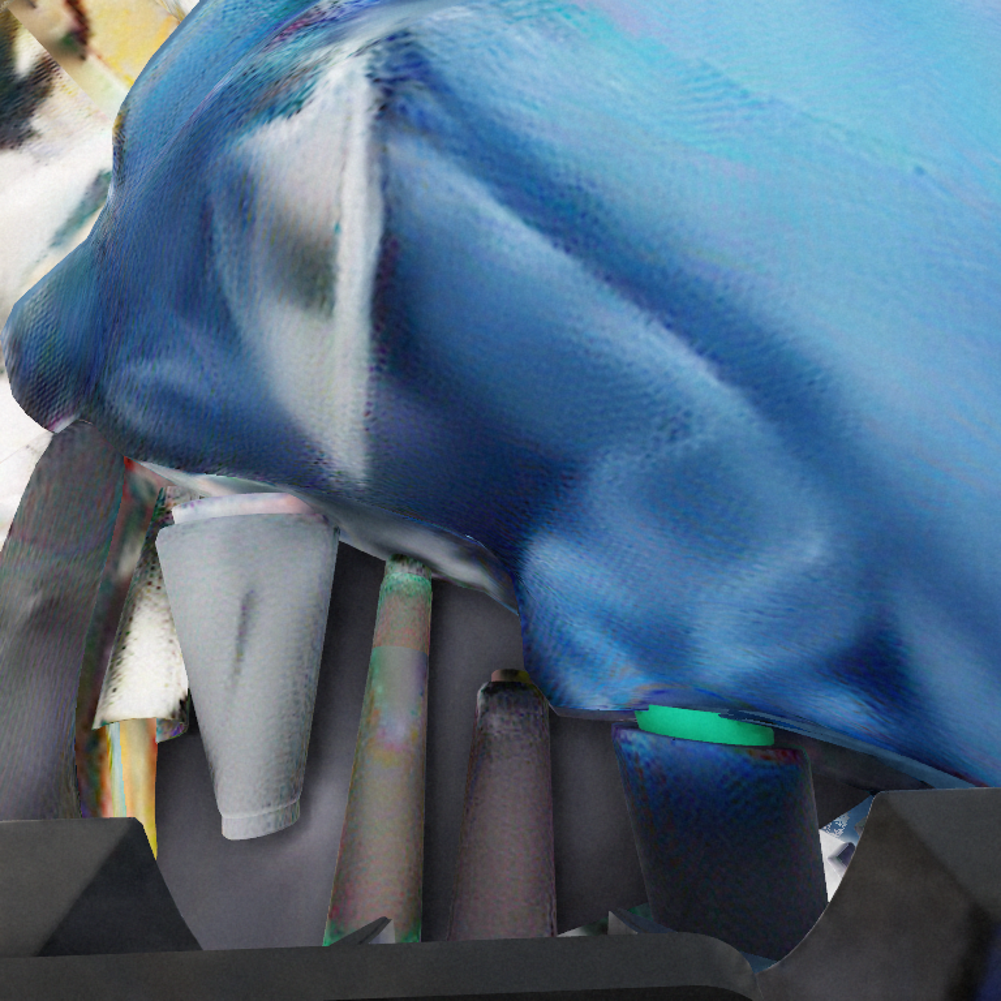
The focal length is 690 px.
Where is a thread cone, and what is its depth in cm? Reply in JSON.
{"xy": [357, 898], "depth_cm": 20.4}
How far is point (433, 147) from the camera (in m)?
0.161
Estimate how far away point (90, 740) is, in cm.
23.4
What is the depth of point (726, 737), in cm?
17.4
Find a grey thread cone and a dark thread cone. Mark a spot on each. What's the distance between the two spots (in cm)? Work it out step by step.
Grey thread cone: pixel (226, 558), depth ≈ 22.2 cm
Dark thread cone: pixel (506, 727), depth ≈ 22.0 cm
Offset across the image ≈ 10.5 cm
Depth offset = 22.2 - 22.0 = 0.2 cm
Straight-line distance = √(offset across the image² + depth offset²) = √(10.5² + 0.2²) = 10.5 cm
